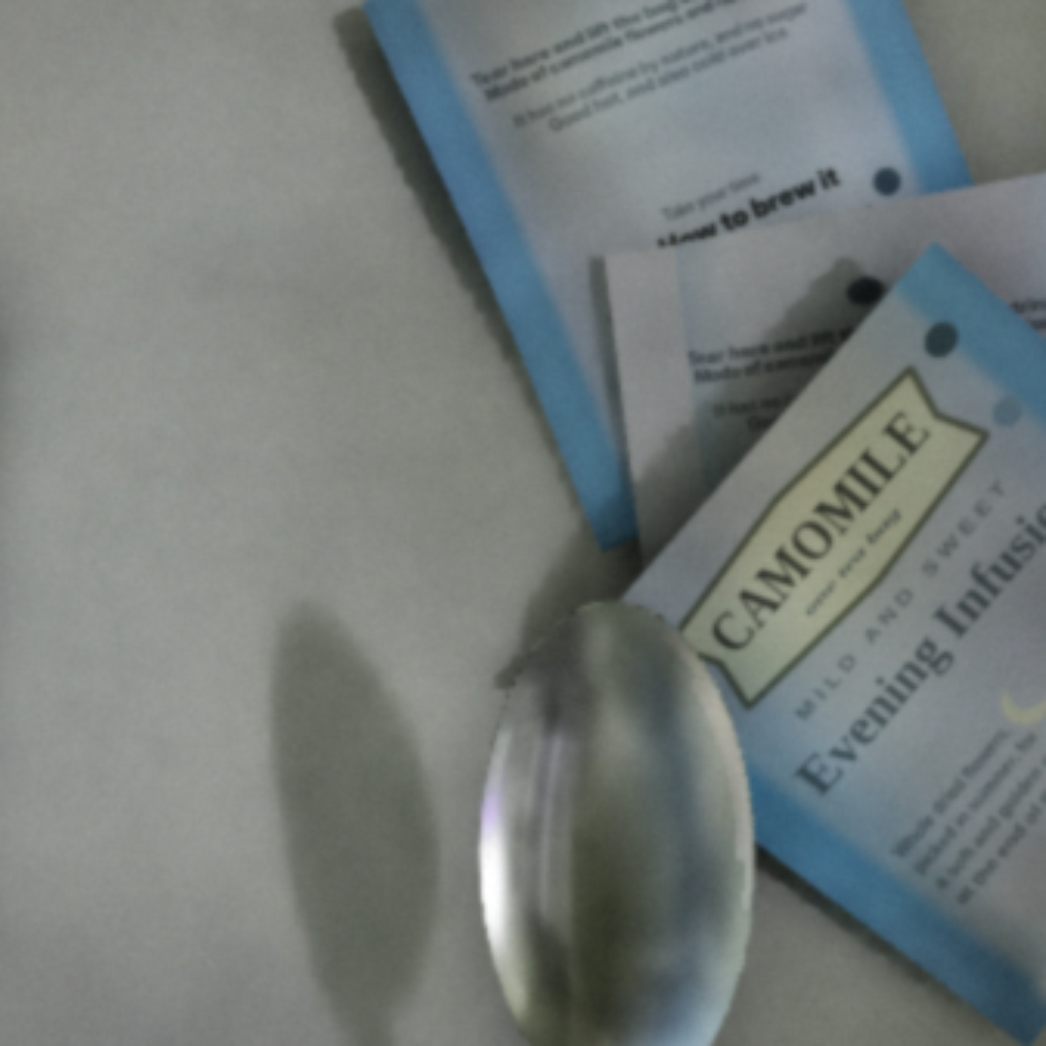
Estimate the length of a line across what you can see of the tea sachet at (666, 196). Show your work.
Real size ≈ 6.4 cm
Edge pixels: (487, 275), (933, 79)
Apparent size = √((933 − 487)² + (275 − 79)²) = 487 px
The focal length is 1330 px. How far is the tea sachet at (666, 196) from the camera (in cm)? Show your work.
Distance from the camera = focal length × real size ÷ apparent size = 1330 × 6.4 ÷ 487 = 17.5 cm
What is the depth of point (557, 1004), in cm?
14.6
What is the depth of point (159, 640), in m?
0.168
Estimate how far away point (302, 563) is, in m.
0.170
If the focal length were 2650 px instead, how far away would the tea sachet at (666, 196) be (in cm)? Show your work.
Distance from the camera = focal length × real size ÷ apparent size = 2650 × 6.4 ÷ 487 = 34.8 cm
